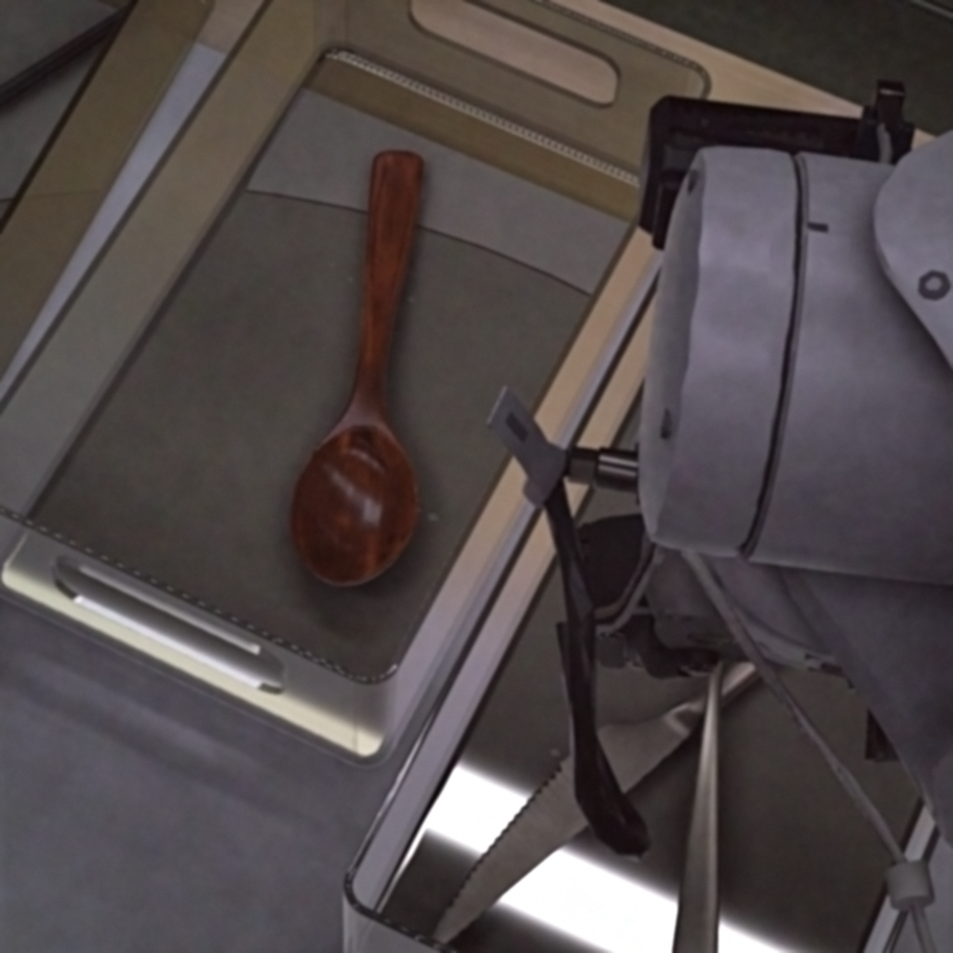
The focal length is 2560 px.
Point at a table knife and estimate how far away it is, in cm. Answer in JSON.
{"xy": [534, 837], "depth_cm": 82.1}
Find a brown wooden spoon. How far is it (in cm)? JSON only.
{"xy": [342, 478], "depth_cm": 87.9}
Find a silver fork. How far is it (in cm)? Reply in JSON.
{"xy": [701, 919], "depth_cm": 80.6}
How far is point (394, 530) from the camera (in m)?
0.87
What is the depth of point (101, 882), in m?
0.82
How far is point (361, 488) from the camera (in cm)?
87.8
